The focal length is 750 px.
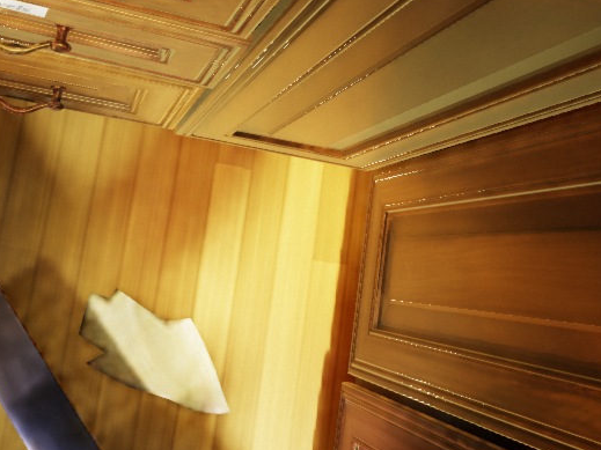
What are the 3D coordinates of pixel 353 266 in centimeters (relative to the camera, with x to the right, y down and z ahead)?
(8.1, 6.2, 117.6)

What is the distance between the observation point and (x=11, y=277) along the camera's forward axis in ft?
3.341

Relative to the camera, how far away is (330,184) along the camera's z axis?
3.838 feet

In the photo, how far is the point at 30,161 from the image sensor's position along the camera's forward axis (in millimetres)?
1031

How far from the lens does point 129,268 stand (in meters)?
1.069

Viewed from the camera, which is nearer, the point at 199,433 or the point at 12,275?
the point at 12,275

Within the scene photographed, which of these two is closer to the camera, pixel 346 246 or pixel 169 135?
pixel 169 135

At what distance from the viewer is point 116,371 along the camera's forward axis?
1055mm

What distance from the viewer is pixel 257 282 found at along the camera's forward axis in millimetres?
1127

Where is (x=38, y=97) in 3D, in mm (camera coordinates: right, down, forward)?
(-318, -154, 878)

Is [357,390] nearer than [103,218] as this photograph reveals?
Yes

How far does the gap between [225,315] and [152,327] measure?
0.108 m

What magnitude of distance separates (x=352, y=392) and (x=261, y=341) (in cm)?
18.7

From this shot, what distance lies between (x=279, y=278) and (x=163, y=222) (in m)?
0.194

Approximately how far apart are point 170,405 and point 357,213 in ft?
1.309

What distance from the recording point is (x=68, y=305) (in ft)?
3.416

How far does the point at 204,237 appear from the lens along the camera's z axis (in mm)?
1104
